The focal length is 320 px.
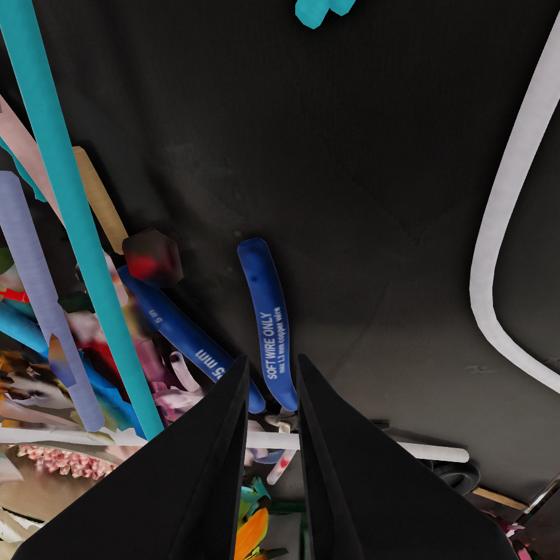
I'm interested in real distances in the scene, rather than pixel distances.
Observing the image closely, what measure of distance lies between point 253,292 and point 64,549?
0.273 feet

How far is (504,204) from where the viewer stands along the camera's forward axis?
0.088m

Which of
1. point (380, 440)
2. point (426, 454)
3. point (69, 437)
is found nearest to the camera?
point (380, 440)

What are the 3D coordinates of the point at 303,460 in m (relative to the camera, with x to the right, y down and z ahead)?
(0.007, 0.053, 0.095)

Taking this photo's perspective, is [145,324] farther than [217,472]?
Yes

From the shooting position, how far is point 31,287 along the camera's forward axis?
0.094 meters

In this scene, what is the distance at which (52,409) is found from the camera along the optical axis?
0.497 feet

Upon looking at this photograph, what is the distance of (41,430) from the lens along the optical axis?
134 millimetres

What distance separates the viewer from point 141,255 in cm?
10.9

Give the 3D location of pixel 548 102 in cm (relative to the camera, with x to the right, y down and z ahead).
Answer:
(6.1, -4.0, 7.1)

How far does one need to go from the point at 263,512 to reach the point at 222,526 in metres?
0.133

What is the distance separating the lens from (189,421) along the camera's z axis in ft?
0.224

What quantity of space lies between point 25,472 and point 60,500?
2.6 cm

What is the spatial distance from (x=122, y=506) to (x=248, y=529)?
0.591 ft

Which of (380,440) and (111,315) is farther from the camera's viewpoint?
(111,315)

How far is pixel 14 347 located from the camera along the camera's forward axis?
124mm

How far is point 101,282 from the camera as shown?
83mm
